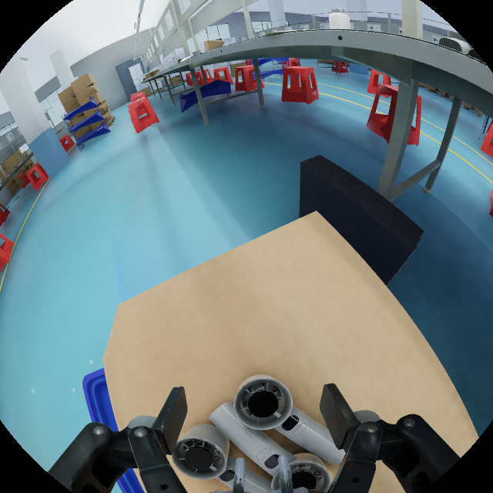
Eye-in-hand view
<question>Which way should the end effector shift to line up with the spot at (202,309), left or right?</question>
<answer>Horizontally, the spot at (202,309) is offset from the gripper to the left.</answer>
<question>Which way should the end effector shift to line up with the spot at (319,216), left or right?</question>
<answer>Horizontally, the spot at (319,216) is offset from the gripper to the right.</answer>
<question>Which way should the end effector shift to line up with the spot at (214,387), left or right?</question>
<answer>Horizontally, the spot at (214,387) is offset from the gripper to the left.</answer>
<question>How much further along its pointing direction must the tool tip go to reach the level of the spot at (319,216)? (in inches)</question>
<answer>Along where the gripper points, the separation between its tips and the spot at (319,216) is 10.5 in.</answer>
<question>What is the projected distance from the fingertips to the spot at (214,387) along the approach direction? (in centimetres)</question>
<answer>Along the gripper's pointing direction, the spot at (214,387) lies ahead of the fingertips by 11.7 cm.</answer>
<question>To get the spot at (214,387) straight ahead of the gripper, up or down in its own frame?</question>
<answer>In the gripper frame, pointing straight at the spot at (214,387) requires the gripper to move down.</answer>
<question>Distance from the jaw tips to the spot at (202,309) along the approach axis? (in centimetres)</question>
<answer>Counting only the direction the gripper points, the spot at (202,309) is ahead of the jaw tips by 18.8 cm.</answer>
